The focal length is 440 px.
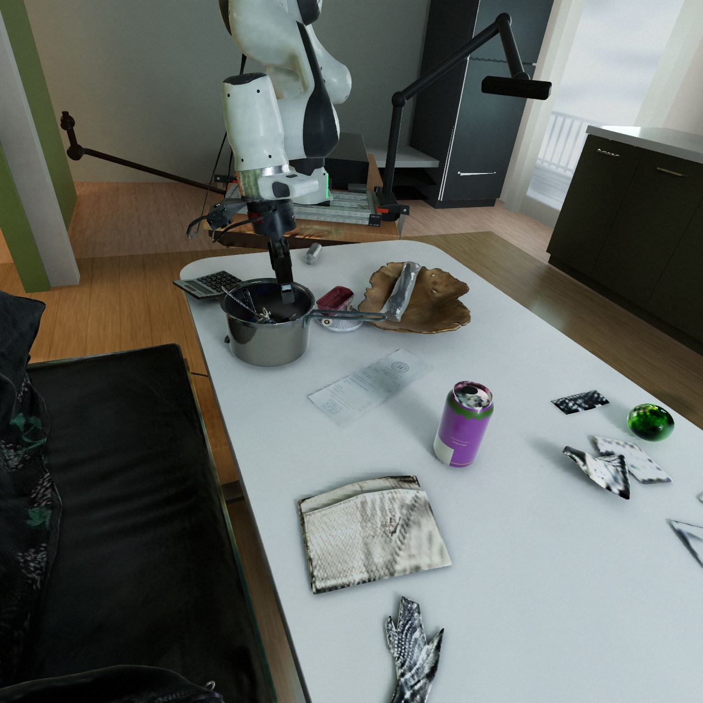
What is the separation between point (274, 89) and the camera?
1.26 m

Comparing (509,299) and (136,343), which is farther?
(136,343)

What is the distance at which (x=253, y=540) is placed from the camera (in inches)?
51.84

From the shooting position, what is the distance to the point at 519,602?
503 mm

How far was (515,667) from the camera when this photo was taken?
1.478ft

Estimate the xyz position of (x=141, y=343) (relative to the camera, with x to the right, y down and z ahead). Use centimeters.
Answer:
(-98.0, -3.7, 205.9)

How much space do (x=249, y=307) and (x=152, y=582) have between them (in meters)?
0.49

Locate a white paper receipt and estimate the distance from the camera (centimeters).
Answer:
(368, 383), 79.7 centimeters

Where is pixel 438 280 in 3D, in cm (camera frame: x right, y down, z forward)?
(20.9, -17.1, 106.7)

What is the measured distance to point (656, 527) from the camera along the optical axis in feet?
1.97

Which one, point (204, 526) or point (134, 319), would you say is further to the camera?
point (134, 319)

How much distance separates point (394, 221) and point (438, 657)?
1.29 m

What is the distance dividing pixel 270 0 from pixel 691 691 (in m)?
1.13

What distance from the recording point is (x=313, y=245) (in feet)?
3.98

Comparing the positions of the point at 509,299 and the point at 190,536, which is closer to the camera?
the point at 190,536

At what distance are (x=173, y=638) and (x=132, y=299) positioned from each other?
6.858ft

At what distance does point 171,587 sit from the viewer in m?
0.69

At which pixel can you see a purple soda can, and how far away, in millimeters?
(464, 405), 592 millimeters

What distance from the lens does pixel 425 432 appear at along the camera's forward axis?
28.01 inches
